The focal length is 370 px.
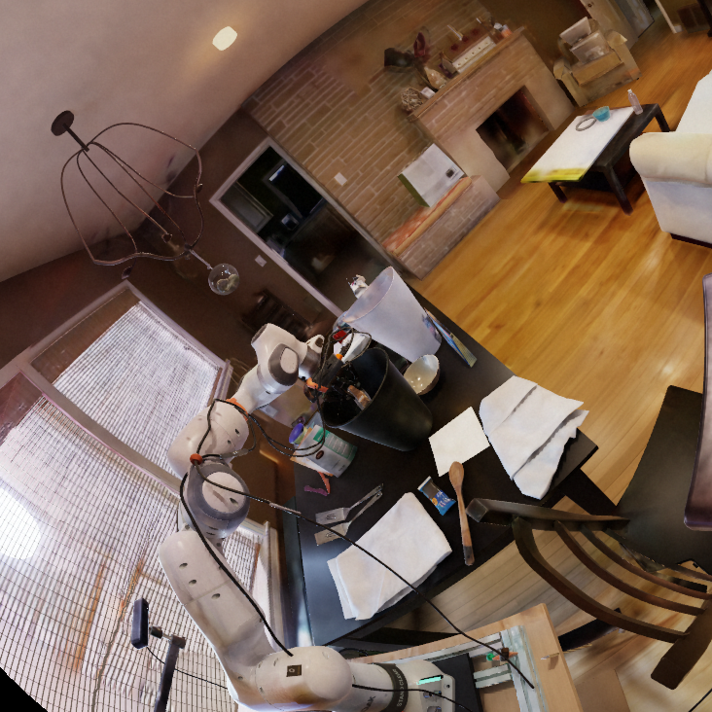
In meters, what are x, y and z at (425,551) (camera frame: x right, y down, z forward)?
(0.163, 0.500, 0.835)

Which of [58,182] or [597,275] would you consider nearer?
[58,182]

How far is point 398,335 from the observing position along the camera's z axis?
1.261 metres

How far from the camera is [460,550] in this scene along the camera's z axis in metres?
0.780

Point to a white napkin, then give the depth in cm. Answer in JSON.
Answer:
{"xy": [462, 428], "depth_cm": 102.0}

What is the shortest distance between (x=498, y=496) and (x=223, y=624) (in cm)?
65.1

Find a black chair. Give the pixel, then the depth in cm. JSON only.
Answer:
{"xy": [657, 494], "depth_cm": 69.7}

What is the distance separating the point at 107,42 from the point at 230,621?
5.790 feet

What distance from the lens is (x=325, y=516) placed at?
1180 millimetres

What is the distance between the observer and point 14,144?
79.6 cm

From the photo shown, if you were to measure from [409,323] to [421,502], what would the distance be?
0.598 metres

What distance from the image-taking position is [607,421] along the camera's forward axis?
1.344 metres

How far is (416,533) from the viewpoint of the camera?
0.890m

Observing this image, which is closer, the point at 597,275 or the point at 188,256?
the point at 188,256

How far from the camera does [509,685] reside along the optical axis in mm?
480

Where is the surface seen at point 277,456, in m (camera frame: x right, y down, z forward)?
(-0.575, 0.746, 2.604)

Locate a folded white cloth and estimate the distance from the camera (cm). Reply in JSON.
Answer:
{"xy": [522, 447], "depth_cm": 79.1}

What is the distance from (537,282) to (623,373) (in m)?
1.027

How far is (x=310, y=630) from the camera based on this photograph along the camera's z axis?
4.244ft

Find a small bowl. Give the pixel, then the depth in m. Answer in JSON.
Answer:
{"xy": [420, 370], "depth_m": 1.307}

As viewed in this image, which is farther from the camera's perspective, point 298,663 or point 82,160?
point 82,160

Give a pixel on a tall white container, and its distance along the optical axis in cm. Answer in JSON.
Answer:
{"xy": [399, 310], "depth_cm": 122.1}
